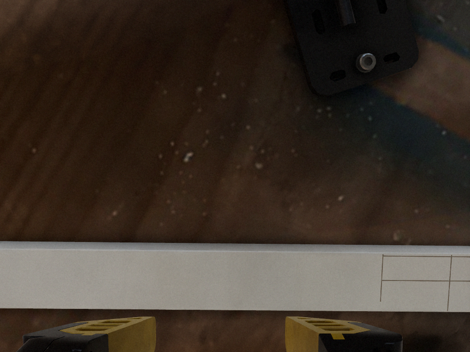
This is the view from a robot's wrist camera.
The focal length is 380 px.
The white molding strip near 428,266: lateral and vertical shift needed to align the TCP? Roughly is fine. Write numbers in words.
Right by five inches, then up by zero inches
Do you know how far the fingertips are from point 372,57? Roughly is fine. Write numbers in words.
Seven inches
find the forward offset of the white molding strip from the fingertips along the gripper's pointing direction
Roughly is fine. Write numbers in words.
Three inches
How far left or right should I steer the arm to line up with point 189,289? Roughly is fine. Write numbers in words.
Left by one inch
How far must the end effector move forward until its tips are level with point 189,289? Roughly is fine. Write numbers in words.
Three inches
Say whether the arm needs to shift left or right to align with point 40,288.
Left
